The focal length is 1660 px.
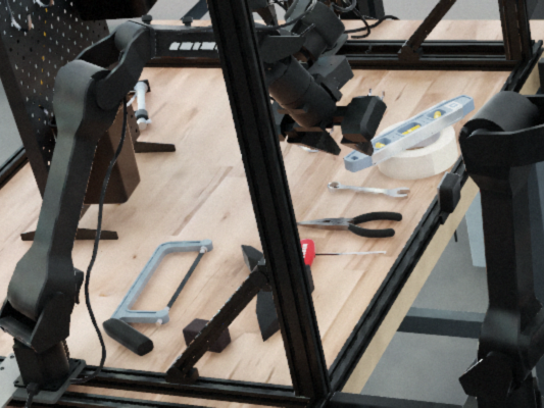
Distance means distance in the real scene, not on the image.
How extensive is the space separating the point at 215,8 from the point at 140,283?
0.636 m

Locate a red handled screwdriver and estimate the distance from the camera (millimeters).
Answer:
[307,254], 2223 millimeters

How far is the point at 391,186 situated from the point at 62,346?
574 mm

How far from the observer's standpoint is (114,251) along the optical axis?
7.737 feet

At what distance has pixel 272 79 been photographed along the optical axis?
2149 mm

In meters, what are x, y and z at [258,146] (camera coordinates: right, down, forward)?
(-0.014, -0.061, 1.768)

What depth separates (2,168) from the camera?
103.08 inches

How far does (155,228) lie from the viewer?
2392 millimetres

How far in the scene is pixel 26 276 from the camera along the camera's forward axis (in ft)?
6.603

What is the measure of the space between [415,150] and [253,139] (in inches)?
25.29

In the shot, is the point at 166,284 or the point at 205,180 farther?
the point at 205,180

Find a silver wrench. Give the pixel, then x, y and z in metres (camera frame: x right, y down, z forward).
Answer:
[394, 196], at (0.172, -0.011, 2.330)

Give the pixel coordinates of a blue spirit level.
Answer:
[353,160]

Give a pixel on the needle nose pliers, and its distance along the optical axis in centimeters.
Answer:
(336,223), 228.4 centimeters

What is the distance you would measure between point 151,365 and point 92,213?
0.441m

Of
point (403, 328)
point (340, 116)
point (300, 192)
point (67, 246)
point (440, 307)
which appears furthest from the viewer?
point (440, 307)

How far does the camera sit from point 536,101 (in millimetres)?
1622

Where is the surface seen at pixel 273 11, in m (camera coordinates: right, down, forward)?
(0.002, -0.286, 2.469)

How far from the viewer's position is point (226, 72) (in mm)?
1735

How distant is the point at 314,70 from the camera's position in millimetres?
2246

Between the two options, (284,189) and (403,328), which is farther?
(403,328)

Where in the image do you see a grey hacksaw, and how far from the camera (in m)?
(129, 341), 2.113 m
